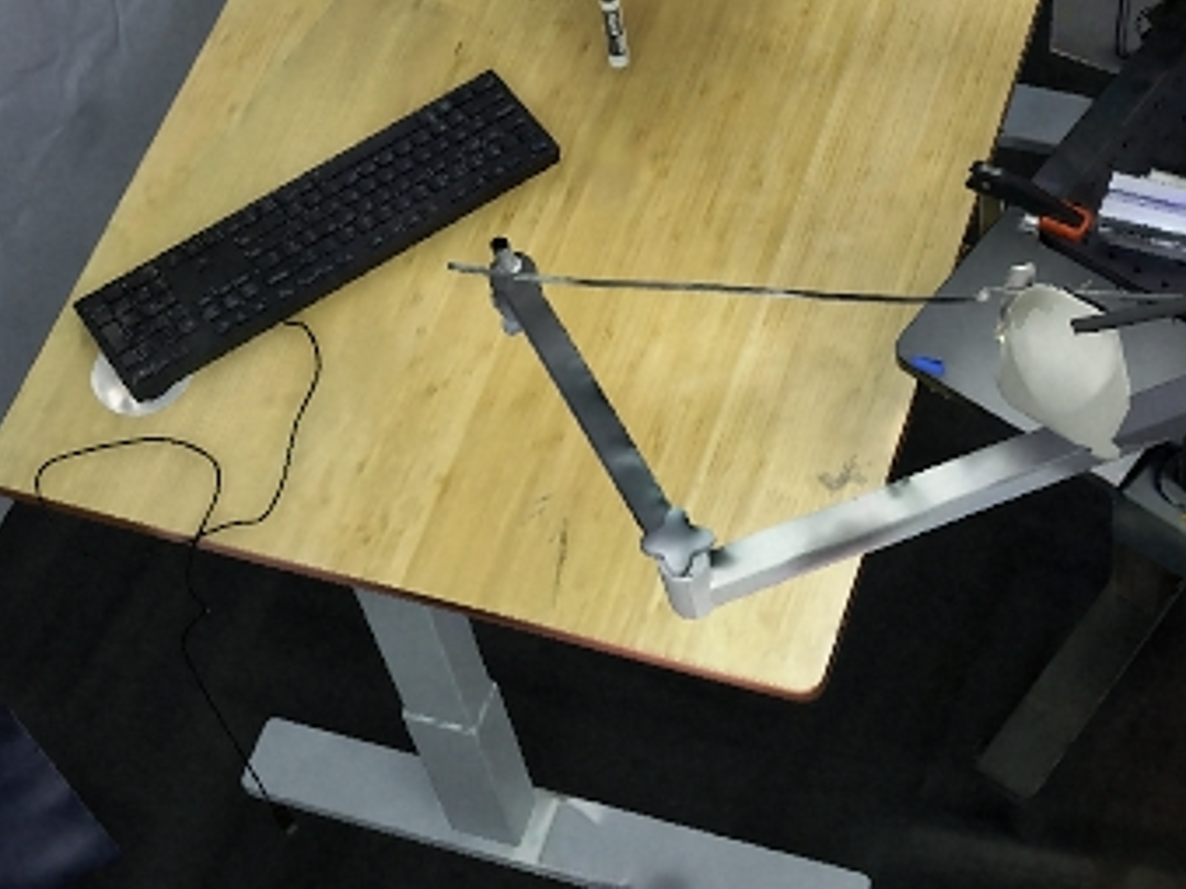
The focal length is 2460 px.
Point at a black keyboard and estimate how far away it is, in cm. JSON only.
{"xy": [341, 239], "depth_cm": 220.4}
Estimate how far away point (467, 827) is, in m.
2.641
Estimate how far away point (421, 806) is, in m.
2.680
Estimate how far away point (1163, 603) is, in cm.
270.0
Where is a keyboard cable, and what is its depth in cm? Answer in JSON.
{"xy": [288, 820], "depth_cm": 245.0}
